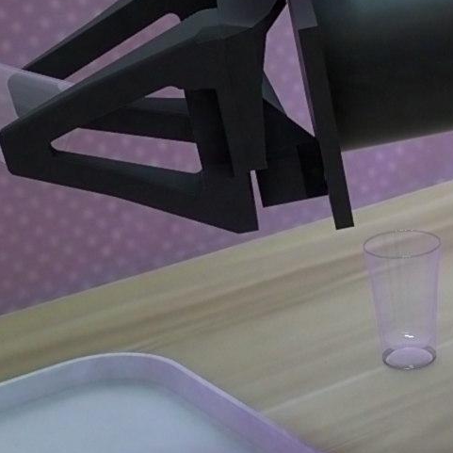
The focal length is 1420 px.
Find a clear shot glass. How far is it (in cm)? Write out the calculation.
Location: (411, 259)
Edge pixels: (401, 230), (401, 369)
Size in pixels = 369 - 230 = 139 px
Real size ≈ 6.1 cm
Distance = focal length × real size / size in pixels = 1420 × 6.1 / 139 = 62.3 cm
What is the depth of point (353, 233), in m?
0.781
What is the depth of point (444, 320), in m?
0.664
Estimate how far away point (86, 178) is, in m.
0.442
